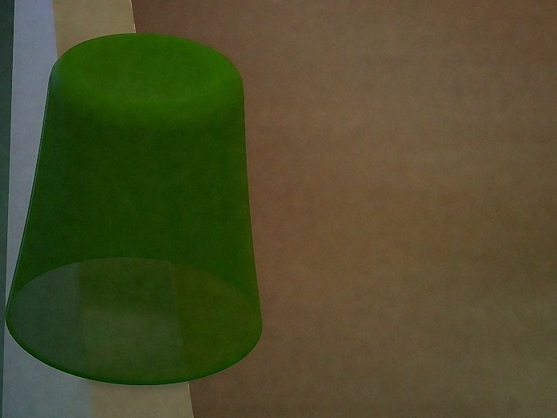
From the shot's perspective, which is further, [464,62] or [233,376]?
[464,62]

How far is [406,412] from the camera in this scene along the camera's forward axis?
1008 millimetres

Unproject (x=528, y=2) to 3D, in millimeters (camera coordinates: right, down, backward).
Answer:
(105, -87, -1311)

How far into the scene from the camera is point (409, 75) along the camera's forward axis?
48.74 inches

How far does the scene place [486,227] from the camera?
1.127 meters

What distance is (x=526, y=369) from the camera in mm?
1038

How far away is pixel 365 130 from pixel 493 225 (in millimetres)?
85

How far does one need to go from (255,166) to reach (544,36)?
179mm

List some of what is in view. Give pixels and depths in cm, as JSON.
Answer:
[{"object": "green plastic cup", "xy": [171, 221], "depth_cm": 87.9}]

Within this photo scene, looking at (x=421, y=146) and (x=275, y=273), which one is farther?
(x=421, y=146)

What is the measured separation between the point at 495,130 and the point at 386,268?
0.125 metres

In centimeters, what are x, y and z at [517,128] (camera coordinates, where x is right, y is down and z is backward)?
(9.2, -3.1, -120.2)

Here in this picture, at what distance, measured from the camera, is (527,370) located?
3.404 ft

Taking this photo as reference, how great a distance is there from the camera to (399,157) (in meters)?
1.172

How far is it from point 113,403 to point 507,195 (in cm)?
30.1

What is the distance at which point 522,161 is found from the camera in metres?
1.176

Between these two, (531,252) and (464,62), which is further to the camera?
(464,62)

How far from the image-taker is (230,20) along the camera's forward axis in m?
1.274
